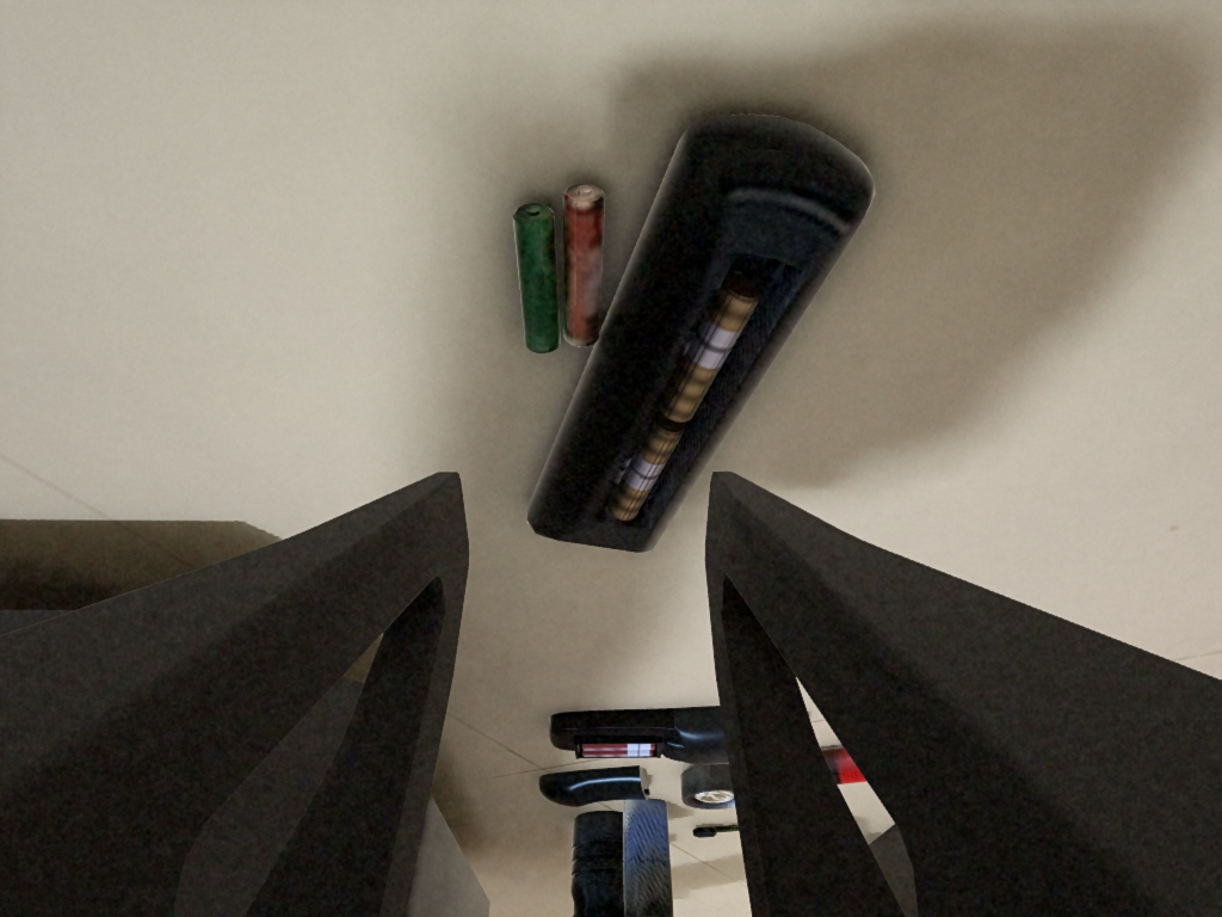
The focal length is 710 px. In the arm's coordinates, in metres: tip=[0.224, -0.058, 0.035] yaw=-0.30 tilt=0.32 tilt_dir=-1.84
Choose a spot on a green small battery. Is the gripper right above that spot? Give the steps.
Green small battery: at (541, 283)
Where the gripper would land: (593, 137)
Error right in the picture ≈ -0.014 m
Error up in the picture ≈ -0.035 m
Picture right, in the arm's axes = (cos(yaw), sin(yaw)) = (cos(-0.30), sin(-0.30)) = (0.955, -0.296)
Picture up, in the arm's axes = (-sin(yaw), cos(yaw)) = (0.296, 0.955)
Move = error right * picture right + error up * picture up = -0.014 * (0.955, -0.296) + (-0.035) * (0.296, 0.955) = (-0.024, -0.029) m
Target = tip + move = (0.224, -0.058) + (-0.024, -0.029) = (0.200, -0.087) m
Length of the move = sqrt((-0.024)^2 + (-0.029)^2) = 0.038 m
Lined up (within 0.02 m)? 0.038 >= 0.02, so no
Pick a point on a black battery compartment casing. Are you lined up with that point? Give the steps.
Black battery compartment casing: at (704, 739)
Where the gripper would land: (593, 137)
Error right in the picture ≈ 0.060 m
Error up in the picture ≈ -0.348 m
Picture right, in the arm's axes = (cos(yaw), sin(yaw)) = (cos(-0.30), sin(-0.30)) = (0.955, -0.296)
Picture up, in the arm's axes = (-sin(yaw), cos(yaw)) = (0.296, 0.955)
Move = error right * picture right + error up * picture up = 0.060 * (0.955, -0.296) + (-0.348) * (0.296, 0.955) = (-0.046, -0.350) m
Target = tip + move = (0.224, -0.058) + (-0.046, -0.350) = (0.178, -0.408) m
Length of the move = sqrt((-0.046)^2 + (-0.350)^2) = 0.353 m
Lined up (within 0.02 m)? 0.353 >= 0.02, so no
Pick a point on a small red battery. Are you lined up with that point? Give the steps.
Small red battery: at (575, 235)
Where the gripper would land: (593, 137)
Error right in the picture ≈ -0.004 m
Error up in the picture ≈ -0.020 m
Picture right, in the arm's axes = (cos(yaw), sin(yaw)) = (cos(-0.30), sin(-0.30)) = (0.955, -0.296)
Picture up, in the arm's axes = (-sin(yaw), cos(yaw)) = (0.296, 0.955)
Move = error right * picture right + error up * picture up = -0.004 * (0.955, -0.296) + (-0.020) * (0.296, 0.955) = (-0.010, -0.018) m
Target = tip + move = (0.224, -0.058) + (-0.010, -0.018) = (0.214, -0.076) m
Length of the move = sqrt((-0.010)^2 + (-0.018)^2) = 0.021 m
Lined up (within 0.02 m)? 0.021 >= 0.02, so no
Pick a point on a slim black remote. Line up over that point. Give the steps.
Slim black remote: at (718, 198)
Where the gripper would land: (593, 137)
Error right in the picture ≈ 0.029 m
Error up in the picture ≈ -0.005 m
Picture right, in the arm's axes = (cos(yaw), sin(yaw)) = (cos(-0.30), sin(-0.30)) = (0.955, -0.296)
Picture up, in the arm's axes = (-sin(yaw), cos(yaw)) = (0.296, 0.955)
Move = error right * picture right + error up * picture up = 0.029 * (0.955, -0.296) + (-0.005) * (0.296, 0.955) = (0.026, -0.013) m
Target = tip + move = (0.224, -0.058) + (0.026, -0.013) = (0.250, -0.071) m
Length of the move = sqrt(0.026^2 + (-0.013)^2) = 0.029 m
Lined up already (within 0.02 m)? 0.029 >= 0.02, so no
